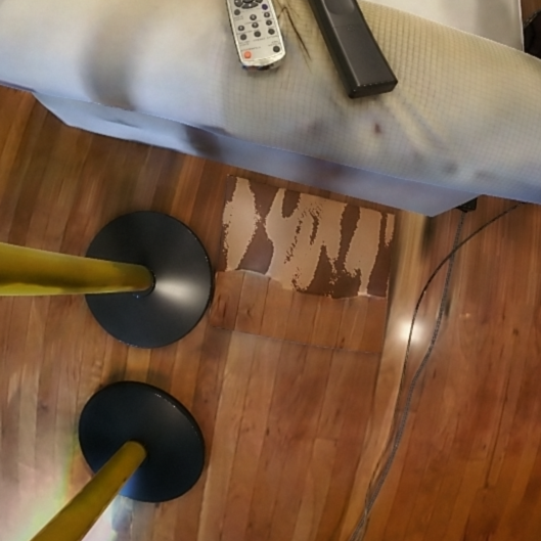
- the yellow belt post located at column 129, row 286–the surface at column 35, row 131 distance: 0.64 meters
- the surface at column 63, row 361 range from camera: 1.01 meters
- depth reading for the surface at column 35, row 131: 1.03 meters
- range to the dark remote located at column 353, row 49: 0.32 meters
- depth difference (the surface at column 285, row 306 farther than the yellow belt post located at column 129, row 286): 0.17 meters
